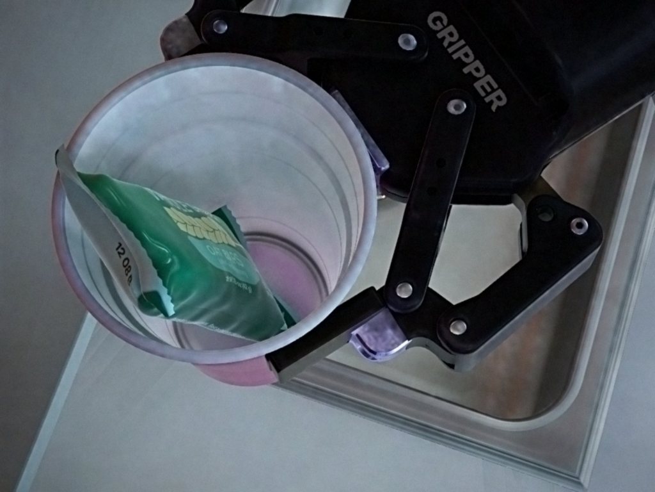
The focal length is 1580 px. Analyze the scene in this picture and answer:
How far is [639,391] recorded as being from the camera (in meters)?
1.165

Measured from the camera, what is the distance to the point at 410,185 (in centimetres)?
47.2

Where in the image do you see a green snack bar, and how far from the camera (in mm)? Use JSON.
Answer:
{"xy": [183, 248], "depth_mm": 440}

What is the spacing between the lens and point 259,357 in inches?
19.24

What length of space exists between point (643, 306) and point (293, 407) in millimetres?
278

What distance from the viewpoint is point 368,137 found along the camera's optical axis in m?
0.474

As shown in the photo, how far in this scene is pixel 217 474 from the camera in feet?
3.626

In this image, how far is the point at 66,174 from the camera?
43.0 centimetres

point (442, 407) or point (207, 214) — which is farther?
point (442, 407)

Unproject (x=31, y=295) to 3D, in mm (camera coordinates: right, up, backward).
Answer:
(-113, -19, -602)

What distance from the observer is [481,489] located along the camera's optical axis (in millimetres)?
1124

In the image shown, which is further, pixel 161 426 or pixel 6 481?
pixel 161 426

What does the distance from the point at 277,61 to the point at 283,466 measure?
64.8 centimetres

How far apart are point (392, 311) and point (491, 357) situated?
0.829 meters

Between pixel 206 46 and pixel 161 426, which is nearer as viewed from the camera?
pixel 206 46

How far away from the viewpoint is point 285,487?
1.108m

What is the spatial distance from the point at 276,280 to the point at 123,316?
0.338 ft

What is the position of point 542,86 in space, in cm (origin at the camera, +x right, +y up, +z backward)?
(6.4, 4.7, -46.9)
